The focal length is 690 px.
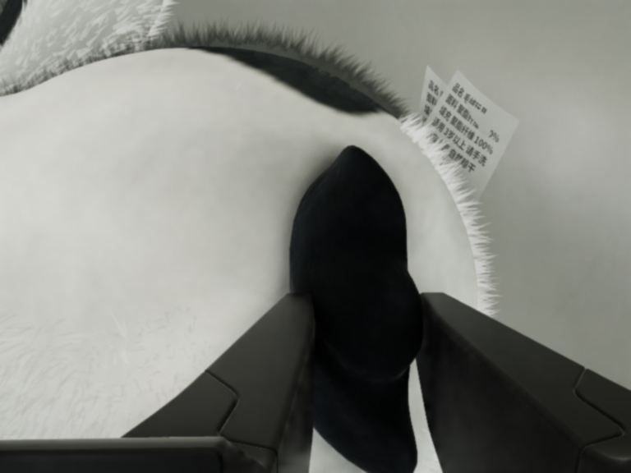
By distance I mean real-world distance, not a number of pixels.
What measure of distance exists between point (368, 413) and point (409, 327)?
0.01 metres

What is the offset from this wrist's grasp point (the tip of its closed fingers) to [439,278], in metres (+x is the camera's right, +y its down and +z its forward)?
(0.018, -0.006, 0.020)

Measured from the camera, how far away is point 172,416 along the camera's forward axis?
0.07 metres

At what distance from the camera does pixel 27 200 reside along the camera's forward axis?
0.384 ft

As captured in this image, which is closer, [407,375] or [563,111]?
[407,375]

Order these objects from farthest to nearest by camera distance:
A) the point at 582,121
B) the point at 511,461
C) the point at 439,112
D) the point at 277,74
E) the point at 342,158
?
the point at 582,121, the point at 439,112, the point at 277,74, the point at 342,158, the point at 511,461

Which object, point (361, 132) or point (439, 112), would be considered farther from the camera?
point (439, 112)

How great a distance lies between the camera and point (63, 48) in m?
0.18

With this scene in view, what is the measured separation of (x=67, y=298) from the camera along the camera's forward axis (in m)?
0.11

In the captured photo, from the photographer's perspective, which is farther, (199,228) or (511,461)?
(199,228)

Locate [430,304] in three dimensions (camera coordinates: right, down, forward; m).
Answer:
(0.017, 0.010, 0.102)

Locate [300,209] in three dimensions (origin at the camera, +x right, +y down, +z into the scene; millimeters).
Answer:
(-3, -4, 114)

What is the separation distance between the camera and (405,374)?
10.8cm

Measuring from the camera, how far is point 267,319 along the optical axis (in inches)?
3.72

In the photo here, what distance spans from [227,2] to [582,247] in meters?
0.22

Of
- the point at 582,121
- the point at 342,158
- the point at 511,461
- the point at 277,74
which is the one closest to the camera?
the point at 511,461

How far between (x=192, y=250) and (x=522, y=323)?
0.27 meters

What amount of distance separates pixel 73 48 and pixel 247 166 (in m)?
0.09

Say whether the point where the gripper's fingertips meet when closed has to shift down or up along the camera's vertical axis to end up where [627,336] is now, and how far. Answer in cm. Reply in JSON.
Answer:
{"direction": "down", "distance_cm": 3.4}

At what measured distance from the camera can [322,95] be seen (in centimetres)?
12.9

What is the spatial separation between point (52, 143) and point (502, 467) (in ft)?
0.29

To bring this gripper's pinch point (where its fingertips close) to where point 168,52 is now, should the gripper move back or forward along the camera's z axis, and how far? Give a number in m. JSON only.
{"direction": "forward", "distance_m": 0.024}

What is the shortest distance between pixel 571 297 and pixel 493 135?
0.656ft

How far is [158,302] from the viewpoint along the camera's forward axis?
0.375 feet

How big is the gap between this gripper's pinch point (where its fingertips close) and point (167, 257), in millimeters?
33

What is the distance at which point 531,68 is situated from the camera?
0.33 meters

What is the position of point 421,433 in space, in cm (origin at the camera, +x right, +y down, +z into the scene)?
(2.0, 3.8, 13.3)
